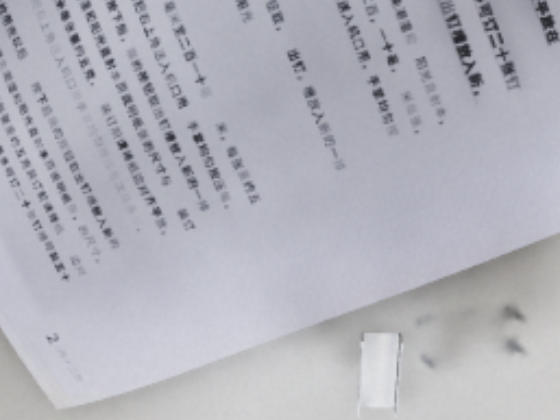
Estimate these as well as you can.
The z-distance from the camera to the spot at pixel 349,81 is one hundred seventy-eight millimetres.
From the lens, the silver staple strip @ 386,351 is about two hundred five millimetres away.
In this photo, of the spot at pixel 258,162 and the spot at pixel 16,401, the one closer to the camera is the spot at pixel 258,162.
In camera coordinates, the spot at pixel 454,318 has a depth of two hundred millimetres.
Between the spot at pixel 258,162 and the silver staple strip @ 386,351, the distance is seventy-two millimetres.
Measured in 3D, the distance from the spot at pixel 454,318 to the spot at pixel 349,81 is eighty millimetres.
